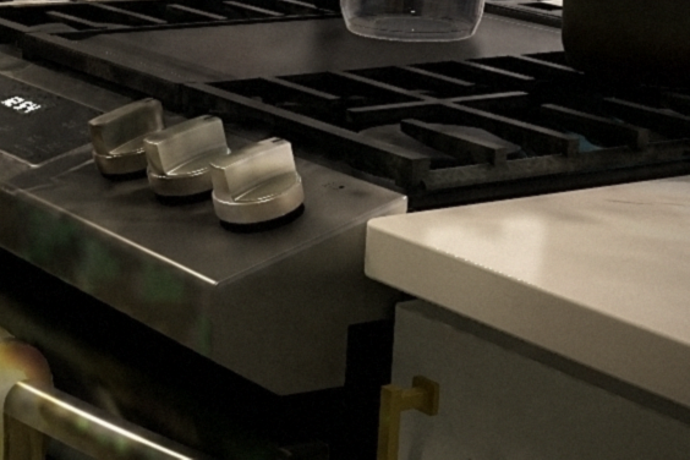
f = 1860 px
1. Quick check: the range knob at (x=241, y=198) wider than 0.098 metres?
No.
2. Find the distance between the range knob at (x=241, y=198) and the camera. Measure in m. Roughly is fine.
Looks like 1.04 metres.
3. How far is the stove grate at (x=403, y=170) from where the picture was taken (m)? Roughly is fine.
Close to 1.08 metres.
